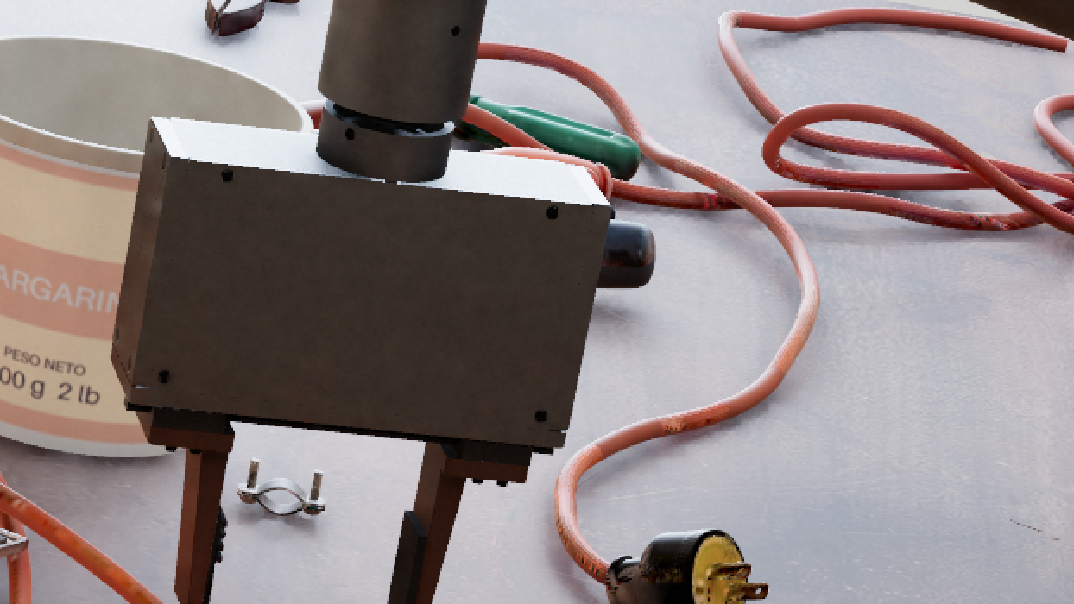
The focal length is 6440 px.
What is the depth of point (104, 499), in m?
2.25
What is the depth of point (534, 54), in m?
2.80
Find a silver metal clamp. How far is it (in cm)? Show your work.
Location: (316, 504)
Edge pixels: (244, 483), (322, 497)
Apparent size = sqrt((322 - 244)**2 + (497 - 483)**2) = 79 px
True size ~ 2.8 cm
Distance from the camera = focal length * true size / apparent size = 6440 * 2.8 / 79 = 228.3 cm
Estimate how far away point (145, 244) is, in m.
2.04
